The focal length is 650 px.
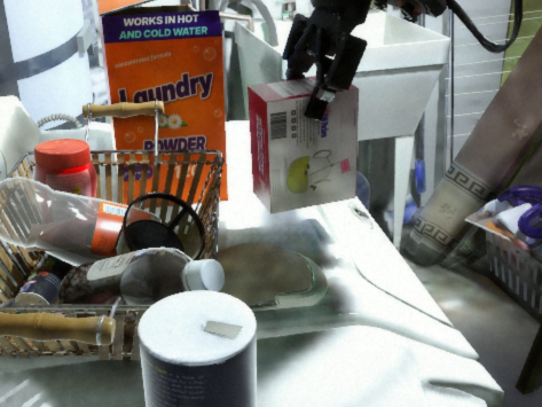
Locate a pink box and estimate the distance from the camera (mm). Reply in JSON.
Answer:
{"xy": [291, 163], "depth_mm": 787}

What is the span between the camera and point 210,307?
48.2cm

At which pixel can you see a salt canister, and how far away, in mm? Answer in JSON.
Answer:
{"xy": [217, 378], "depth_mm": 437}

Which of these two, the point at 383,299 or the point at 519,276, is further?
the point at 519,276

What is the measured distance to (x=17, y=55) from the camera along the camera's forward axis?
1.28 m

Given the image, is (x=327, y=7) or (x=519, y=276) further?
(x=519, y=276)

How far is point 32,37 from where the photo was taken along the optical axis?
129.4 centimetres

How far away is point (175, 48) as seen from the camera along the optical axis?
0.84 meters

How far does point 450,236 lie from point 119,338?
2134mm

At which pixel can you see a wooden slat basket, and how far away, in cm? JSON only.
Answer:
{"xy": [20, 341], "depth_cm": 59.1}

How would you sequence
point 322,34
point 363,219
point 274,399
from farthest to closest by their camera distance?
point 363,219, point 322,34, point 274,399

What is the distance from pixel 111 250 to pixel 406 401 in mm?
329

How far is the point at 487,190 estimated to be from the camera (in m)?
2.51

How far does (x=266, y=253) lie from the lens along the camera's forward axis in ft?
2.59

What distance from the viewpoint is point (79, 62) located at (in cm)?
143.7

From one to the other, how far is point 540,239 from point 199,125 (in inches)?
64.16

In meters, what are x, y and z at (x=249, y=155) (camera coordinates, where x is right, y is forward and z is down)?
(-0.037, 1.116, -0.082)

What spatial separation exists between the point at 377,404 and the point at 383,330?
12.4 cm

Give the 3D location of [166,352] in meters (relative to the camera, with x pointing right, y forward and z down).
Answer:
(-0.070, 0.436, 0.101)

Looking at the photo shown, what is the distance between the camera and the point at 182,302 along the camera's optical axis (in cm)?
48.8
